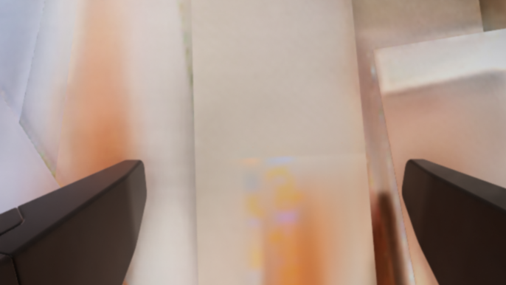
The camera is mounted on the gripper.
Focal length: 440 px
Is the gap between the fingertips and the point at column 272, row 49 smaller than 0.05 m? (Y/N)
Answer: Y
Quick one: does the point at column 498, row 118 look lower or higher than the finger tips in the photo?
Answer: higher
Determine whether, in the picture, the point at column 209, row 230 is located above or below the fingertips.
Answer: below
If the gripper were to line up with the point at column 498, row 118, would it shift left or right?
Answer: right
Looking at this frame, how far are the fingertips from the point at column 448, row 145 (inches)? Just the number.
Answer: 2.0
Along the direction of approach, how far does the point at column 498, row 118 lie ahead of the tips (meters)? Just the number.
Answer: 0.018
